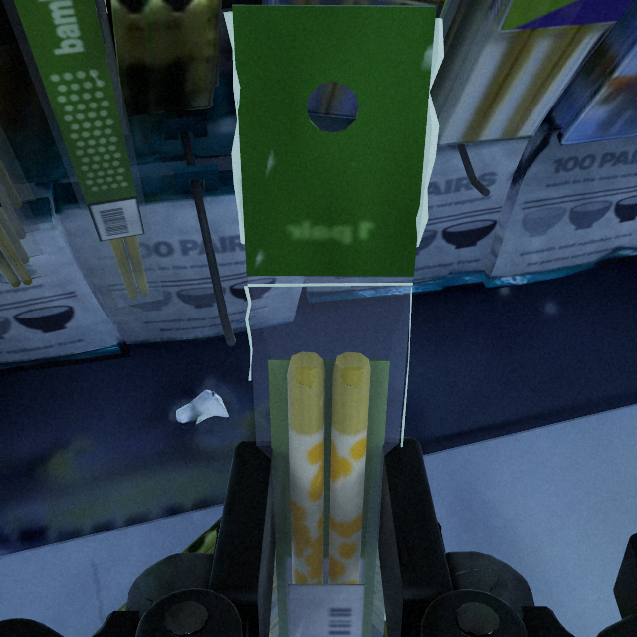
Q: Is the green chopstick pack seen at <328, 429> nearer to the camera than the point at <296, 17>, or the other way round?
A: point at <296, 17>
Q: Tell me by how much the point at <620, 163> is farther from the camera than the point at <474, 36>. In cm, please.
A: 22.7
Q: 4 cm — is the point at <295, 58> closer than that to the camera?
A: no
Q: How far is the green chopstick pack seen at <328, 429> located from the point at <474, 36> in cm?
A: 31.1
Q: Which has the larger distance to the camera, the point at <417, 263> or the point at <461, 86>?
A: point at <417, 263>
